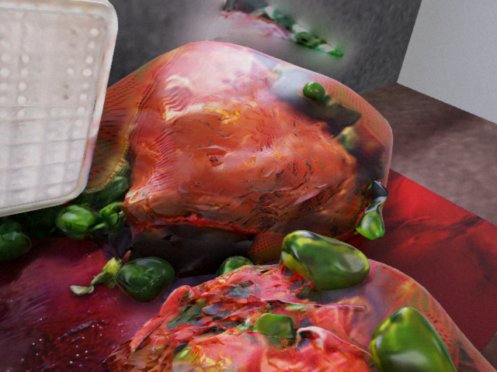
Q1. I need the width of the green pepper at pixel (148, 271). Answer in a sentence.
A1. The true width of the green pepper at pixel (148, 271) is 3 in.

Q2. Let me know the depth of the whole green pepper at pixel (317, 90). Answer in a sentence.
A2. Looking through the camera, the whole green pepper at pixel (317, 90) is about 44 in away.

